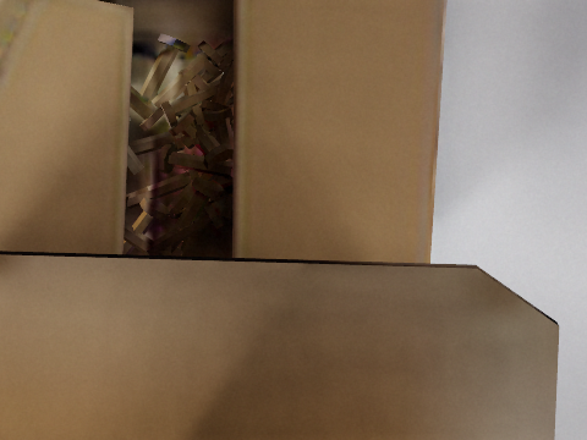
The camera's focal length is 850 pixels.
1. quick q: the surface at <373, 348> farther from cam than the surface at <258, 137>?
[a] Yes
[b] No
[b]
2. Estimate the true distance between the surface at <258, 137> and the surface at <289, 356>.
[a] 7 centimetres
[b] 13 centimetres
[a]
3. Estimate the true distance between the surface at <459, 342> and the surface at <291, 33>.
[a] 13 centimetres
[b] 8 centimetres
[b]
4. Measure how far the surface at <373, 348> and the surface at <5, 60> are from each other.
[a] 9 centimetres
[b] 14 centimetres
[a]
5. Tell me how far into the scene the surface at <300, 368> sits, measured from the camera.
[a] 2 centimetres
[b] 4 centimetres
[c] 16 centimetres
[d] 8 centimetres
[d]
